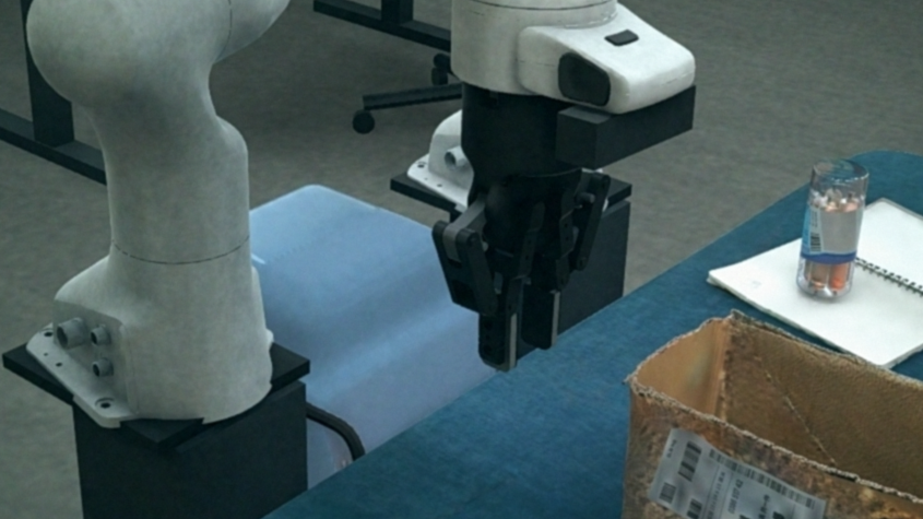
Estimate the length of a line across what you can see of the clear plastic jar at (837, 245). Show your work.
True span ≈ 5.2 cm
Endpoints: (801, 240), (857, 248)
Span in the image = √((857 - 801)² + (248 - 240)²) = 57 px
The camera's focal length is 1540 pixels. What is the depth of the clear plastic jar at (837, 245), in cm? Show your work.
Depth = focal length × true span / span in the image = 1540 × 5.2 / 57 = 140.5 cm
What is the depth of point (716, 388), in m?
1.16
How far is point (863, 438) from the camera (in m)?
1.10
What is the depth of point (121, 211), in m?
1.20
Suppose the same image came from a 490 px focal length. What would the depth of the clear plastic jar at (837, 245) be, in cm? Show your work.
Depth = focal length × true span / span in the image = 490 × 5.2 / 57 = 44.7 cm
